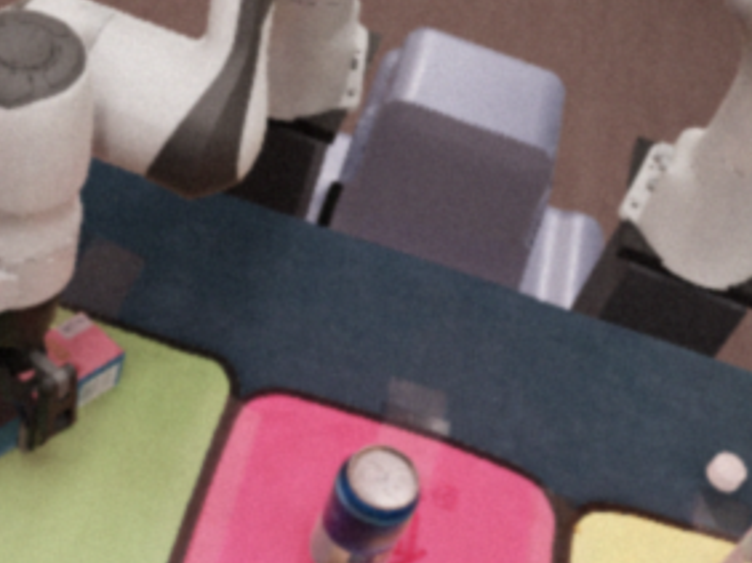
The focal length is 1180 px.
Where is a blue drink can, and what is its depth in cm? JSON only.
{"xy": [372, 478], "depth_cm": 85.0}
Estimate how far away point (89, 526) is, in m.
0.877
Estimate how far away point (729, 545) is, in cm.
104.6
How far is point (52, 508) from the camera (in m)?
0.879
